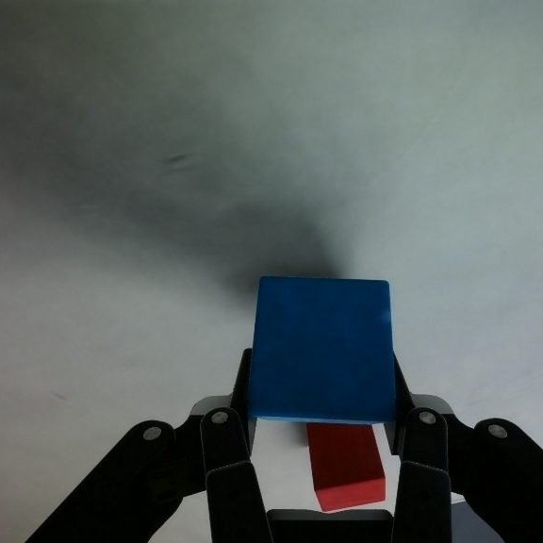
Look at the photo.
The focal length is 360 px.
- What's the actual width across the blue cube at pixel column 298, row 343?
A: 0.049m
B: 0.032m
- A: 0.049m
- Checking: how far is the blue cube at pixel column 298, row 343 from the red cube at pixel column 353, row 466?
A: 0.173m
B: 0.330m
C: 0.629m
D: 0.091m
- A: 0.173m
- I'm trying to figure out if the red cube at pixel column 353, row 466 or the blue cube at pixel column 298, row 343 is closer to the camera. Which?
A: the blue cube
B: the red cube
- A: the blue cube
